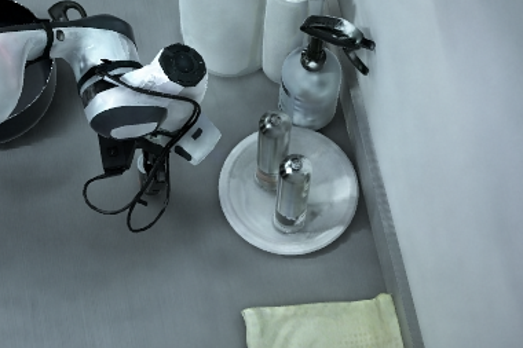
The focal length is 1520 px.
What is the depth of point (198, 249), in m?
2.452
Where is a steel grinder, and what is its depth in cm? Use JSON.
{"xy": [260, 179], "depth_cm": 246.4}
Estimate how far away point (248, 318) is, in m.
2.381
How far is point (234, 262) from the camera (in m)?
2.443
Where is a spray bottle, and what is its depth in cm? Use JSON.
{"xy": [313, 103], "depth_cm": 244.3}
